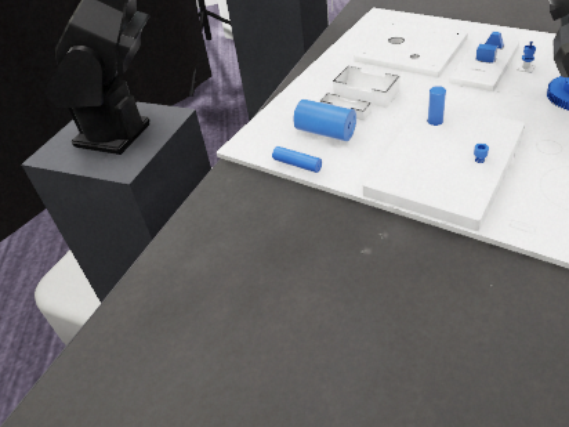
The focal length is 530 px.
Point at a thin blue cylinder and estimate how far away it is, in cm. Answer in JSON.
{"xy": [314, 166], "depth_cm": 49.8}
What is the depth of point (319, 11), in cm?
99.2
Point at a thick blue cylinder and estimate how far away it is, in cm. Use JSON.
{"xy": [334, 115], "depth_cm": 52.4}
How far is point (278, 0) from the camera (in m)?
0.900
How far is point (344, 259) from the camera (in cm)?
43.1
